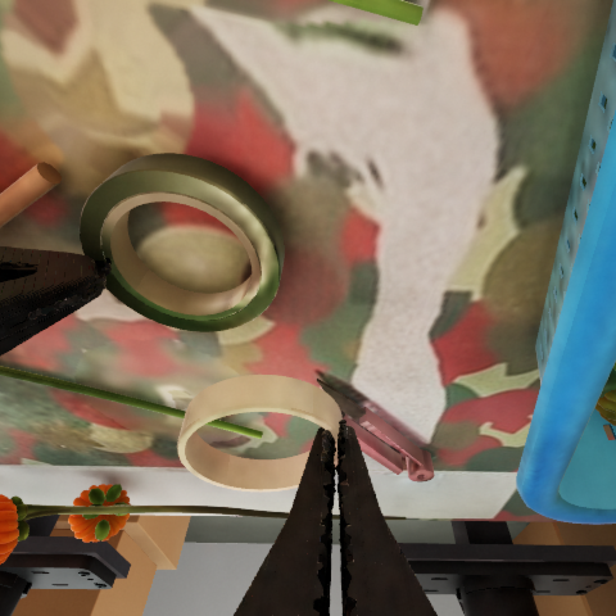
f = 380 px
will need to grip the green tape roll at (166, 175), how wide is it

I'd say 0.061 meters.

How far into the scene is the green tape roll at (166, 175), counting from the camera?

Roughly 0.104 meters from the viewpoint.

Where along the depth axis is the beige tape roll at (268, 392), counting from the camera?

The depth is 0.102 meters.

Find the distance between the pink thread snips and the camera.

Estimated at 0.215 meters.

